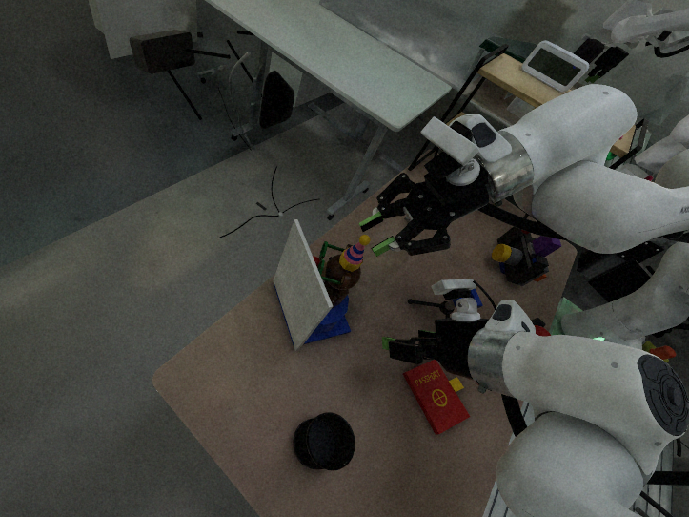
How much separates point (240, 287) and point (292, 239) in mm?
1137

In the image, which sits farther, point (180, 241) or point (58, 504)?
point (180, 241)

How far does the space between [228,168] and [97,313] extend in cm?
121.1

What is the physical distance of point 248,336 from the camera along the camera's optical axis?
24.12 inches

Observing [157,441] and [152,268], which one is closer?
[157,441]

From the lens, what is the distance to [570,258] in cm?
116.0

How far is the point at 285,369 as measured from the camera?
60.6 cm

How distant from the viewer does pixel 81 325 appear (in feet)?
3.873

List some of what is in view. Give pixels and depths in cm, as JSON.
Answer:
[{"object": "party hat", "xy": [354, 260], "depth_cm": 53.5}, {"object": "white upright panel", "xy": [315, 304], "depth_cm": 50.4}, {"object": "passport", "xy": [432, 393], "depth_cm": 68.7}, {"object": "white digital clock", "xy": [555, 63], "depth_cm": 91.7}, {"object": "black cylindrical bin", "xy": [322, 433], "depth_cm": 56.5}]

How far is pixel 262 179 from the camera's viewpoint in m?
2.064

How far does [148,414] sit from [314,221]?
1383mm

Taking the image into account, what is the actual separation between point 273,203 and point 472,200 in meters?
1.670

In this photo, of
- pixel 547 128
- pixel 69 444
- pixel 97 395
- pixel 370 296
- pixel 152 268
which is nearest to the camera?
pixel 547 128

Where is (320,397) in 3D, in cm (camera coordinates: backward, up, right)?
(-60.5, -27.4, -5.4)

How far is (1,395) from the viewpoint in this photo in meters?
0.952

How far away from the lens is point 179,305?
1.398 metres

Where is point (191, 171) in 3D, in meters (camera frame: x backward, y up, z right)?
(-1.881, 0.571, -1.018)

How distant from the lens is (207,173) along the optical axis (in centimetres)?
192.1
